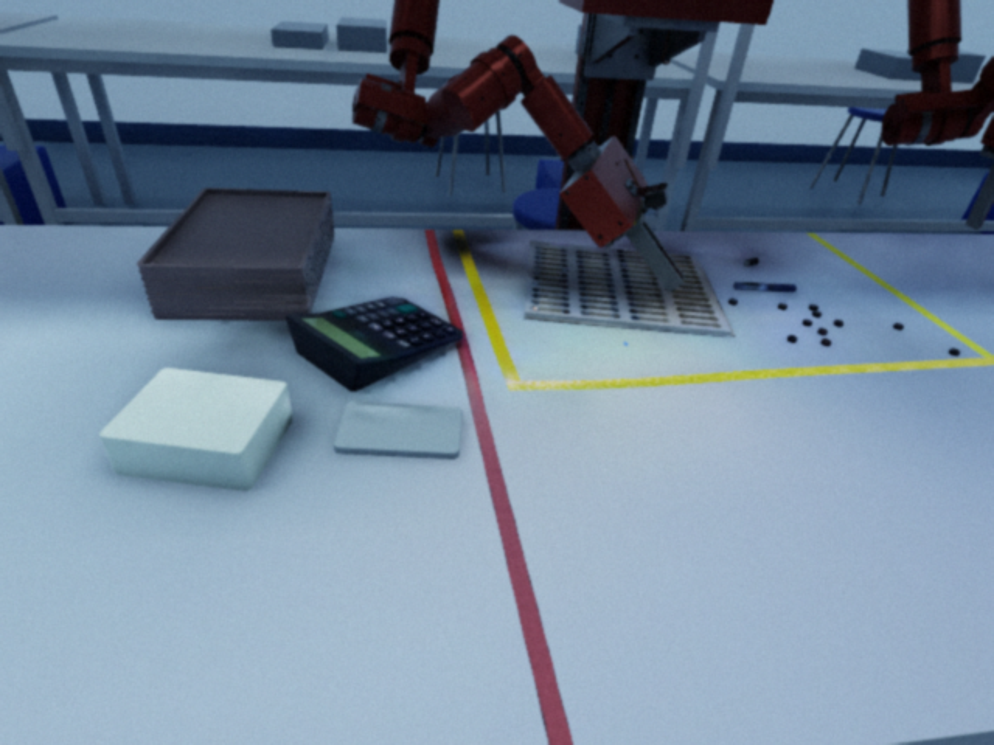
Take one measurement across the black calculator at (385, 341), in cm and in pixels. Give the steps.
Actual size ~ 16.4 cm
Edges: (301, 356), (460, 329)
Size in pixels = sqrt((460 - 301)**2 + (356 - 329)**2) = 161 px
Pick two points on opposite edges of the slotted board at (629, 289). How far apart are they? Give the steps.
Actual size ~ 24.2 cm
Edges: (526, 280), (717, 297)
Size in pixels = sqrt((717 - 526)**2 + (297 - 280)**2) = 192 px
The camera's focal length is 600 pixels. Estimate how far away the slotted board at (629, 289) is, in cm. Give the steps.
Distance = focal length * actual size / size in pixels = 600 * 24.2 / 192 = 75.6 cm
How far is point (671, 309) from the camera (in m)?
0.73
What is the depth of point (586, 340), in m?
0.67
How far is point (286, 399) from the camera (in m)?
0.51
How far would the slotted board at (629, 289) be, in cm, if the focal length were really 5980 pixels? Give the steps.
Distance = focal length * actual size / size in pixels = 5980 * 24.2 / 192 = 753.7 cm
